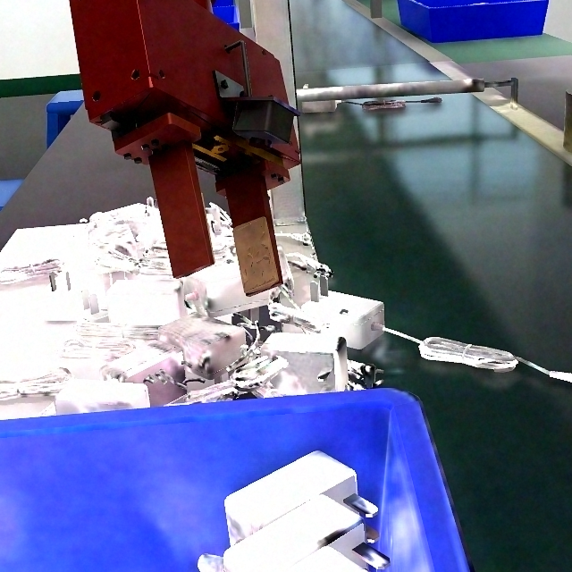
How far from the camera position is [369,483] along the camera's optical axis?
40.7 centimetres

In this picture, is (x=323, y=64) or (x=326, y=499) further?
(x=323, y=64)

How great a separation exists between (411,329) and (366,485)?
29.4 cm

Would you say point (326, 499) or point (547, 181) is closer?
point (326, 499)

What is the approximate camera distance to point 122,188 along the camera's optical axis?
1.15 metres

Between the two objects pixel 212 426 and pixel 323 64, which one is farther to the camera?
pixel 323 64

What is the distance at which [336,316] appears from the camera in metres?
0.66

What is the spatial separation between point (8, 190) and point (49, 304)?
161.6 centimetres

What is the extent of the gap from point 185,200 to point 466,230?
0.48 metres

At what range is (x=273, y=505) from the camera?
14.51 inches

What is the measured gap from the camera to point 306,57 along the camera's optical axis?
2.02 meters

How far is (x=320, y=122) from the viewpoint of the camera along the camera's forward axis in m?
1.39

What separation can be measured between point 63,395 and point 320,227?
42.8 centimetres

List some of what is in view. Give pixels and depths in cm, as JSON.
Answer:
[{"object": "white power adapter", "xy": [367, 316], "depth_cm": 66.0}]

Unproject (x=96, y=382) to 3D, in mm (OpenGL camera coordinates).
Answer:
(-117, -60, -568)

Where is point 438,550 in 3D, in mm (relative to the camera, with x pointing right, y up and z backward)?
(50, -87, -303)

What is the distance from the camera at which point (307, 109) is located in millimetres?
1458

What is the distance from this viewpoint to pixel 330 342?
59.5 centimetres
